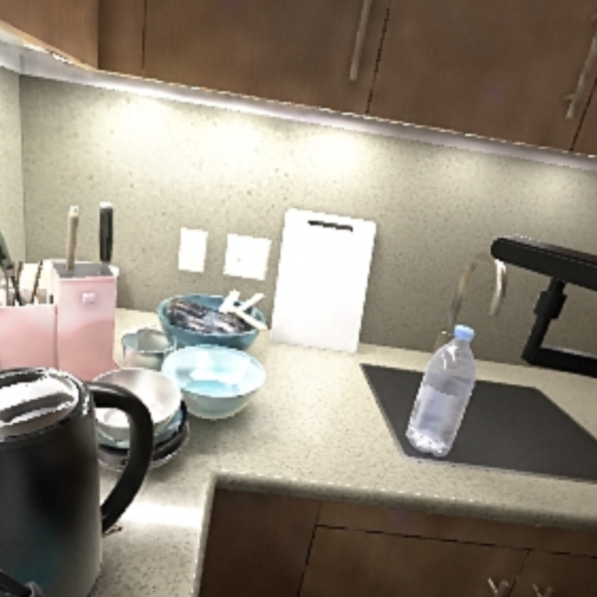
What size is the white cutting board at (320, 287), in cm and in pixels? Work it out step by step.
Real span ≈ 36.8 cm
Opposite edges: (311, 348), (331, 216)
Span in the image = sqrt((331 - 311)^2 + (348 - 216)^2) = 134 px
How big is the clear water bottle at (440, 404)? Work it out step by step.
Real span ≈ 22.5 cm
Opposite edges: (426, 452), (461, 340)
Span in the image = sqrt((461 - 426)^2 + (452 - 340)^2) = 117 px
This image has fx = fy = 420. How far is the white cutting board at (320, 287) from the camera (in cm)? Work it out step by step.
Depth = focal length * real span / span in the image = 420 * 36.8 / 134 = 115.3 cm
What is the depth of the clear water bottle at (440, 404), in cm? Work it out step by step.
Depth = focal length * real span / span in the image = 420 * 22.5 / 117 = 80.8 cm
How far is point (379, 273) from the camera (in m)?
1.199
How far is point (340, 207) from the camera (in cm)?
113.7
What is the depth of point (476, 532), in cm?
75.1
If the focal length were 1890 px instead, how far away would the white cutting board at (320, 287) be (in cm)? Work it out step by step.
Depth = focal length * real span / span in the image = 1890 * 36.8 / 134 = 519.0 cm
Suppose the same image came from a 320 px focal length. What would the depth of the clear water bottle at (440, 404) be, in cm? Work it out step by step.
Depth = focal length * real span / span in the image = 320 * 22.5 / 117 = 61.5 cm
